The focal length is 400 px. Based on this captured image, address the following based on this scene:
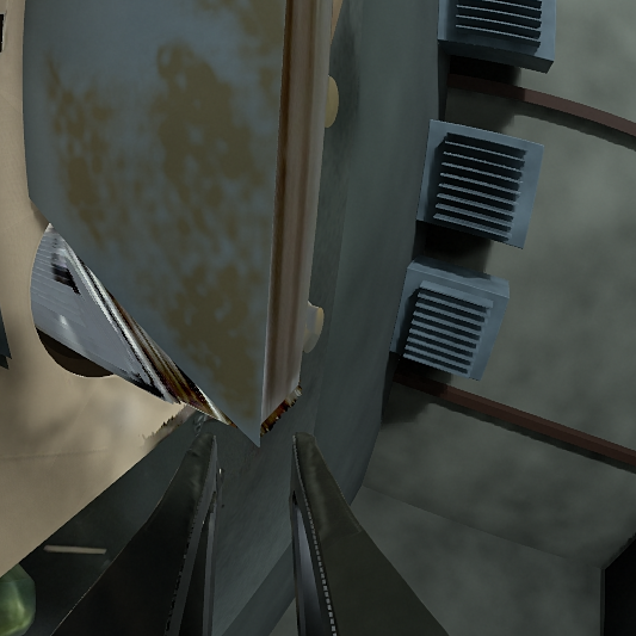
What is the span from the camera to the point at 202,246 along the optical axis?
0.12 m

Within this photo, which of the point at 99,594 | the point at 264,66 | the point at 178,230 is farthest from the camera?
the point at 178,230

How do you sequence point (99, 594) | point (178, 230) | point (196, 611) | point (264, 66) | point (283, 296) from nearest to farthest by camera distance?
1. point (99, 594)
2. point (196, 611)
3. point (264, 66)
4. point (178, 230)
5. point (283, 296)

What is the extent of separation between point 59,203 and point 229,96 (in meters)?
0.07

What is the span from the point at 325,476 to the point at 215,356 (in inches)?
3.00

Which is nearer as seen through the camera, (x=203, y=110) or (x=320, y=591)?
(x=320, y=591)

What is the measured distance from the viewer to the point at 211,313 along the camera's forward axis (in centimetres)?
13.5

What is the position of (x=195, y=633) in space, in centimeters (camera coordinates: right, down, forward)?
(-2.6, 7.2, 6.9)

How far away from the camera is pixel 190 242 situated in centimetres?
12.4

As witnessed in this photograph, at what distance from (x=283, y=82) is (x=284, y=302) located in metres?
0.08

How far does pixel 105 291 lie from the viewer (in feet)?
0.46

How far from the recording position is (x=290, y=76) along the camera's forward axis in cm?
10.8

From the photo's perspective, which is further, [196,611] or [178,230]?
[178,230]

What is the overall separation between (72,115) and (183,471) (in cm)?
12.0

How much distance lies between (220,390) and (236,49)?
0.389 ft

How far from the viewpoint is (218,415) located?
0.510 feet

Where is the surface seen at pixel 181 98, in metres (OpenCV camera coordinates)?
(-0.038, -0.066, 0.103)

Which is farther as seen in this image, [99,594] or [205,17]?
[205,17]

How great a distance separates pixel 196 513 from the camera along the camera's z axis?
0.07 m

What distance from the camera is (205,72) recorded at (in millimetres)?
99

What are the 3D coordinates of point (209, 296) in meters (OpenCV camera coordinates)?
(-0.036, -0.007, 0.132)

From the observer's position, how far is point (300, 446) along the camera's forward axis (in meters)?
0.09

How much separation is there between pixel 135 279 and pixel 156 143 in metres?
0.05
